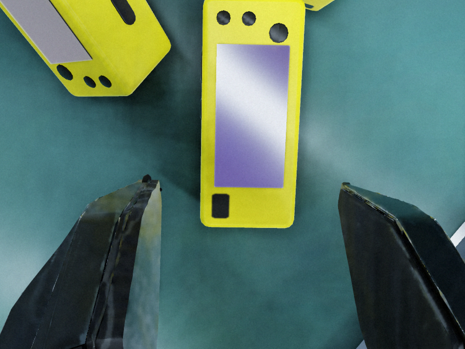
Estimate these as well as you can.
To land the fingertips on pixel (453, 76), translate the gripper 65 millimeters to the right, 13 millimeters up and 41 millimeters forward.
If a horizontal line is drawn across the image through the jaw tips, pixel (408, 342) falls below it.
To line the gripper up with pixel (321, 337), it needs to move 29 millimeters to the right.
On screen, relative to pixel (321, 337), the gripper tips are higher.
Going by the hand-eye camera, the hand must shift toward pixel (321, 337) down.
